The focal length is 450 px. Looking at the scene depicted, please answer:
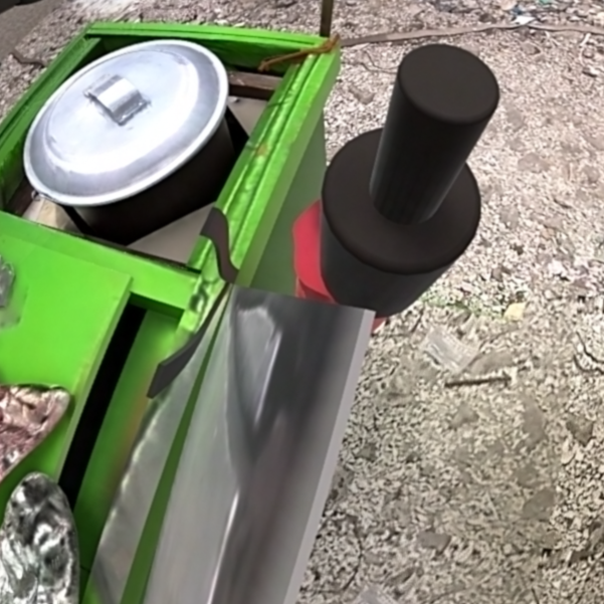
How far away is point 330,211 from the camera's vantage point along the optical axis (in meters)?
0.141

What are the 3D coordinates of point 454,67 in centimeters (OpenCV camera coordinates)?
(3.3, -5.1, 8.5)

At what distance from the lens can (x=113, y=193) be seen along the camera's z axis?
0.416m

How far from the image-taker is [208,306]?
14.75 inches

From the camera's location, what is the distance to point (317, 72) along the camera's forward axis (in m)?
0.473

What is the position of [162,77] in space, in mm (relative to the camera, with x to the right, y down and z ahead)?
(-164, -251, 449)

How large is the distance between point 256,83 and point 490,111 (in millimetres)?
543

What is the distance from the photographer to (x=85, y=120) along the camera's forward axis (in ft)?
1.429

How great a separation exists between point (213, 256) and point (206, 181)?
164mm

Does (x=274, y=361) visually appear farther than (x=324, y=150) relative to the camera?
No

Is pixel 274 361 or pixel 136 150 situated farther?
pixel 136 150

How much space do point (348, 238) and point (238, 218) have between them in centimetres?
28.2

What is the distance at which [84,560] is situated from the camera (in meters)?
0.341

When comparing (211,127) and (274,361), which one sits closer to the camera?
(274,361)

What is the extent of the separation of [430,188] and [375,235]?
0.029 metres

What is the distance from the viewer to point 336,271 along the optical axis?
0.173 m

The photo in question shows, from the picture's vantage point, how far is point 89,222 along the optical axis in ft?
1.713
